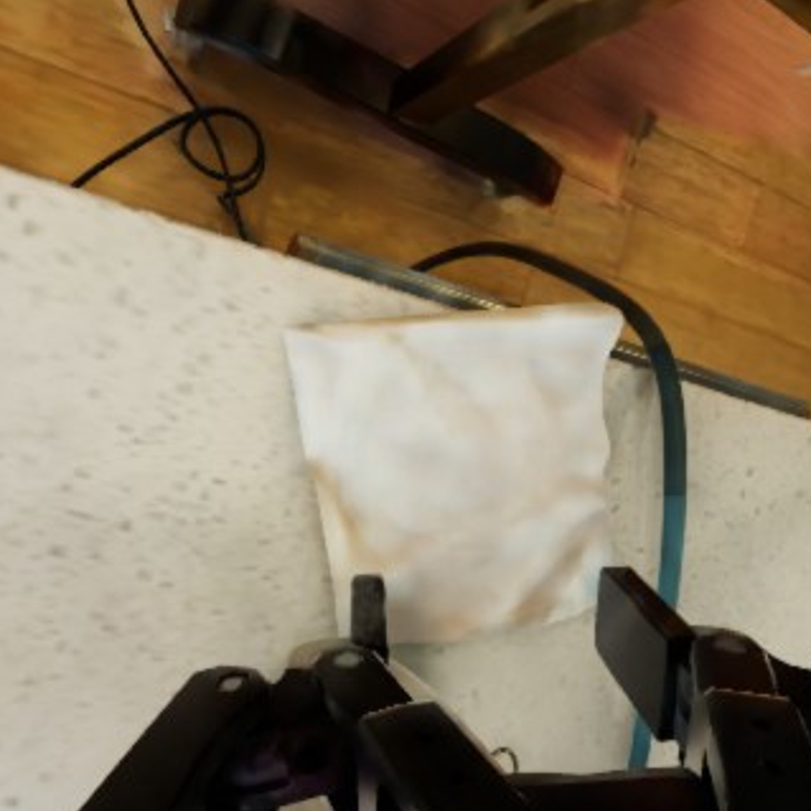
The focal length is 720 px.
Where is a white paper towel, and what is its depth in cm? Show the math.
Position in the image: (502, 466)
Edge pixels: (451, 313), (476, 635)
Span in pixels = √((476 − 451)² + (635 − 313)²) = 323 px
Actual span ≈ 12.0 cm
Depth = focal length × actual span ÷ span in pixels = 720 × 12.0 ÷ 323 = 26.7 cm
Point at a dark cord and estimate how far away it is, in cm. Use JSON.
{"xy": [667, 400], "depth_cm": 27.5}
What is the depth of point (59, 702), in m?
0.227
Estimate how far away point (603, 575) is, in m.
0.163
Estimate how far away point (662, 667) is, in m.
0.134
